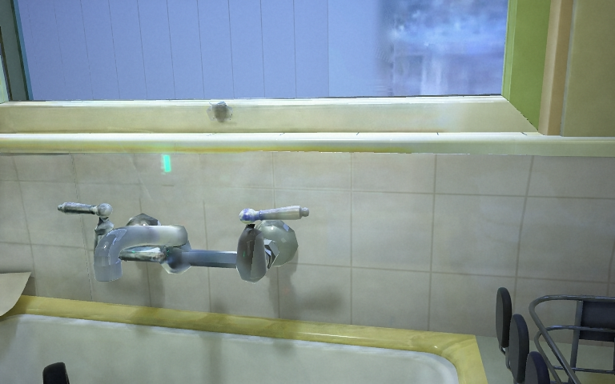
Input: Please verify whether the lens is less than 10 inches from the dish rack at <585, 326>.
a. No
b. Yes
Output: a. No
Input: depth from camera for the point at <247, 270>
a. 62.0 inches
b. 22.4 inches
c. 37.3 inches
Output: b. 22.4 inches
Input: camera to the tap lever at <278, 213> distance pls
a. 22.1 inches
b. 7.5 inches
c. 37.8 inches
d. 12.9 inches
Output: a. 22.1 inches
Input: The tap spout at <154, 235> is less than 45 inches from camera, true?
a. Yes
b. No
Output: a. Yes
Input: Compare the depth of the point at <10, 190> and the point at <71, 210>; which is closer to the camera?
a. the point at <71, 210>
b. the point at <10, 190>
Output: a. the point at <71, 210>
